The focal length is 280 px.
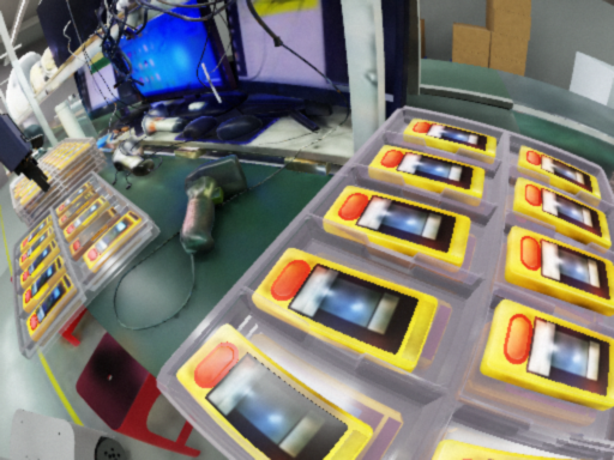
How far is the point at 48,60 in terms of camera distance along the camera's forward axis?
0.71 metres

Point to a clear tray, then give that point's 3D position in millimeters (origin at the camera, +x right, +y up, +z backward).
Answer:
(82,280), at (-351, -79, -332)

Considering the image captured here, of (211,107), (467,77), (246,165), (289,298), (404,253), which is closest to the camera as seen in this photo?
(289,298)

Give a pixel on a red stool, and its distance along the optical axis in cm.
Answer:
[128, 393], 57.7 cm

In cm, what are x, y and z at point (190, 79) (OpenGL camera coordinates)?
(-31.2, 40.2, -62.6)

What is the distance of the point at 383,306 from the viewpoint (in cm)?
18.5

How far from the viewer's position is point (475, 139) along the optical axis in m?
0.32

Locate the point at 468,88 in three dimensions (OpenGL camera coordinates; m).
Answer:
(0.501, 0.441, -0.689)

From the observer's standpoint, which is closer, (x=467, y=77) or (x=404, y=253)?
(x=404, y=253)

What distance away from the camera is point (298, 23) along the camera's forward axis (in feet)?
1.32

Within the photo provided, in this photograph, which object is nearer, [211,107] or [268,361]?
[268,361]

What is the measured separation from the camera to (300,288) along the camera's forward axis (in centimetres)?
20.6

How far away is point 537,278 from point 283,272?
0.21 meters

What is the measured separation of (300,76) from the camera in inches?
18.80

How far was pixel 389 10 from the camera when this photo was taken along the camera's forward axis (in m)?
0.29

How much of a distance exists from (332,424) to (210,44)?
0.70m

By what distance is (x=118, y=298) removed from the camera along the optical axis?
354 millimetres

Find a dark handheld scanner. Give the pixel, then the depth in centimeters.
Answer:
(202, 185), 42.5 centimeters

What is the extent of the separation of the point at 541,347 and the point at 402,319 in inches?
4.29

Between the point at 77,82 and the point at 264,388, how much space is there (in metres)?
1.42
